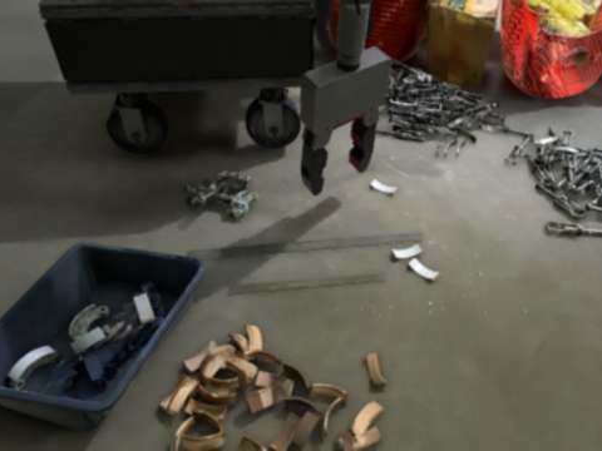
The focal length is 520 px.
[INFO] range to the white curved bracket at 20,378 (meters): 0.87
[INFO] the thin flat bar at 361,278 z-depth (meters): 1.03
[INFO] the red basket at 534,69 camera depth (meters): 1.45
